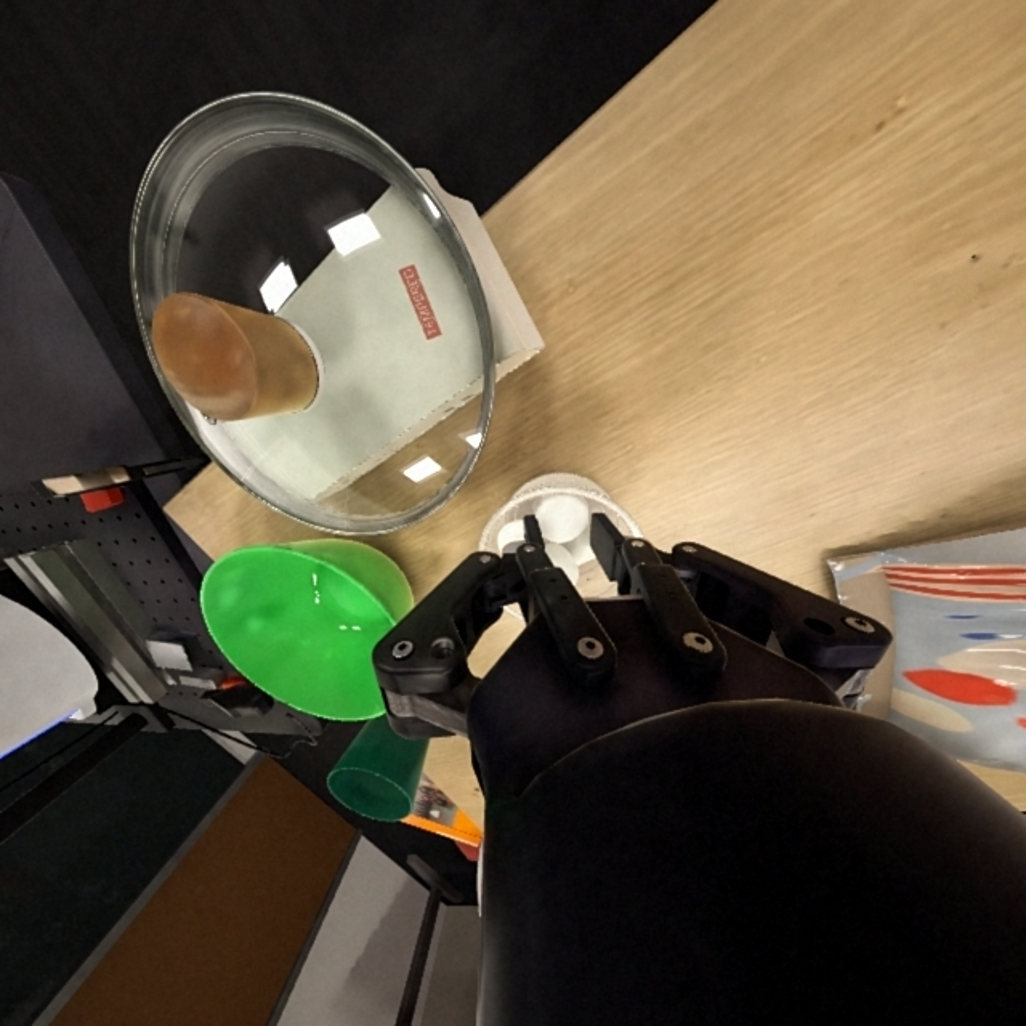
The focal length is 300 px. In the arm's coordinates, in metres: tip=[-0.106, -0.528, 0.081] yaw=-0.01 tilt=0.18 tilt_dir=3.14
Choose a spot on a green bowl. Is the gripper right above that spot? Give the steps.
Green bowl: pixel (323, 640)
Where the gripper would land: (562, 517)
Offset right in the image ≈ -0.212 m
Offset up in the image ≈ -0.131 m
Image right, in the arm's axes = (cos(yaw), sin(yaw)) = (cos(-0.01), sin(-0.01)) = (1.000, -0.010)
Image up, in the arm's axes = (-sin(yaw), cos(yaw)) = (0.010, 1.000)
Move = offset right · image right + offset up · image up = -0.212 · (1.000, -0.010) + (-0.131) · (0.010, 1.000) = (-0.213, -0.129) m
New position = tip + move = (-0.106, -0.528) + (-0.213, -0.129) = (-0.319, -0.657) m
Length of the move = √((-0.213)² + (-0.129)²) = 0.249 m
Lined up (within 0.02 m)? 0.249 ≥ 0.02, so no
